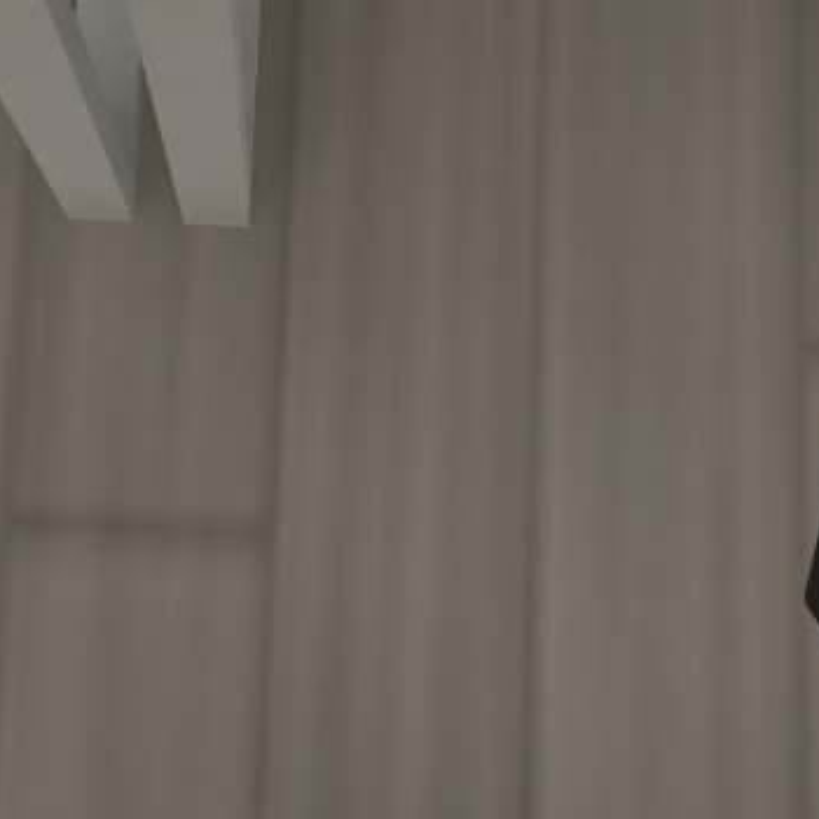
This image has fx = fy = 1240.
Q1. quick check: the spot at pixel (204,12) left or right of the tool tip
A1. left

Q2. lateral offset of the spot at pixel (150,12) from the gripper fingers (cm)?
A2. left: 6.3 cm

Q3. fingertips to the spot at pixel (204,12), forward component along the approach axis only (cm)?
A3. approximately 43.0 cm

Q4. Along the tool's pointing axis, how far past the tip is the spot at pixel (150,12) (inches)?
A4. approximately 17.0 in

